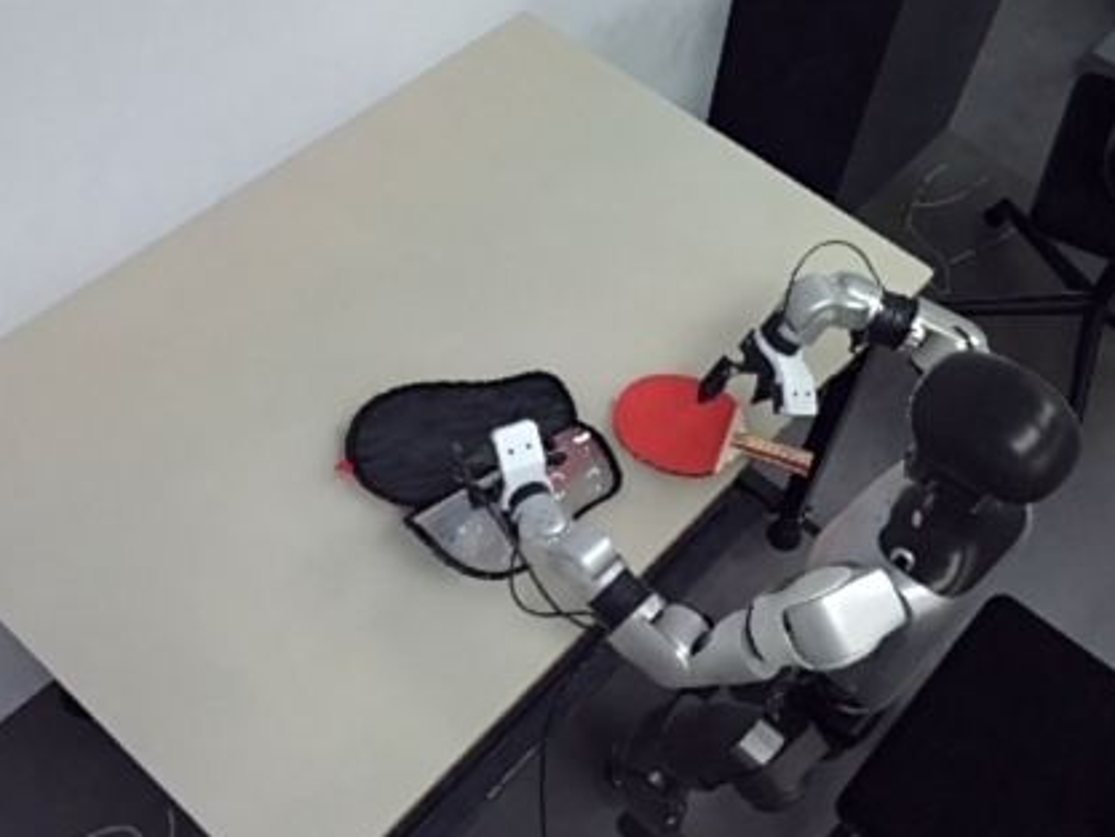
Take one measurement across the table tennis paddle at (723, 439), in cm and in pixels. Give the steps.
True size ≈ 25.3 cm
Opposite edges: (615, 403), (808, 467)
Size in pixels = sqrt((808 - 615)^2 + (467 - 403)^2) = 203 px
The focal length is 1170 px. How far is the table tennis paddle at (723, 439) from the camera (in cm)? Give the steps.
Depth = focal length * true size / size in pixels = 1170 * 25.3 / 203 = 145.8 cm
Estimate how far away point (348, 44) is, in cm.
165.8
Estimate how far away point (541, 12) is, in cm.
197.4
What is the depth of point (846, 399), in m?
1.928
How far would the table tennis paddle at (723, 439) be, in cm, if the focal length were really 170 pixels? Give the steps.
Depth = focal length * true size / size in pixels = 170 * 25.3 / 203 = 21.2 cm
